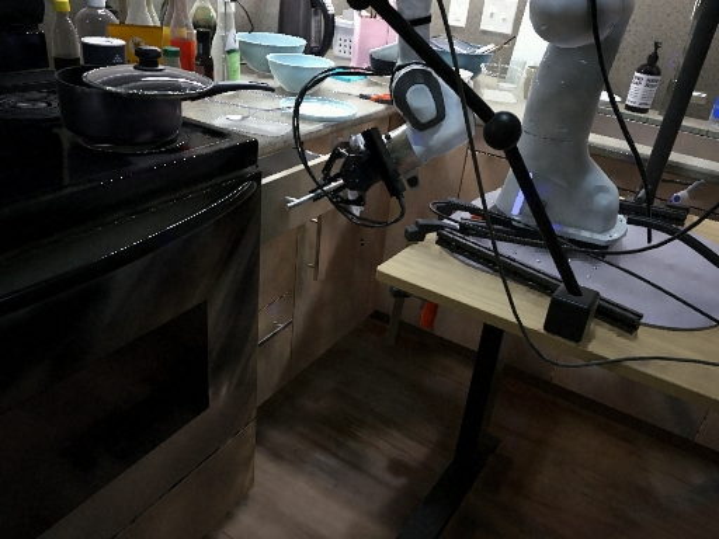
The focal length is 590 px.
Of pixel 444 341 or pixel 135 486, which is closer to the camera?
pixel 135 486

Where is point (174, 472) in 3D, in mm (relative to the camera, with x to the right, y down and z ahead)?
(-355, 390, 1142)

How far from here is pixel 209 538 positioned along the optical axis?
4.496ft

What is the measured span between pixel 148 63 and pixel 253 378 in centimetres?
66.5

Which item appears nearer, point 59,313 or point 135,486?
point 59,313

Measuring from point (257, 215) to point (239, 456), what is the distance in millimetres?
582

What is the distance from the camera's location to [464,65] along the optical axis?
6.219 ft

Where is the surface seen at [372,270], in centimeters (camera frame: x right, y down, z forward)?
(4.4, 0.2, 197.4)

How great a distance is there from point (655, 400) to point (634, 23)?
1.18 metres

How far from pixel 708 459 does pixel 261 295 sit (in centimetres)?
140.6

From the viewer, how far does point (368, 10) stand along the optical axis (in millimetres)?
2349

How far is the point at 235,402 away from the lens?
4.090ft

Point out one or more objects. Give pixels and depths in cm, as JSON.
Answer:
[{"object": "dark saucepan", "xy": [152, 115], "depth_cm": 92.3}, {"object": "round disc", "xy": [316, 110], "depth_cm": 147.0}, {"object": "glass lid", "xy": [150, 82], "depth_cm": 89.7}]

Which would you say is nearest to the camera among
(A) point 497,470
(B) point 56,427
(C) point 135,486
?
(B) point 56,427

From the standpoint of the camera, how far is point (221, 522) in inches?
55.48

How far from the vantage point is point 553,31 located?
0.82 metres

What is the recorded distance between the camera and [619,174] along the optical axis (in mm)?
1521

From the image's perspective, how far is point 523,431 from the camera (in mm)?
1795
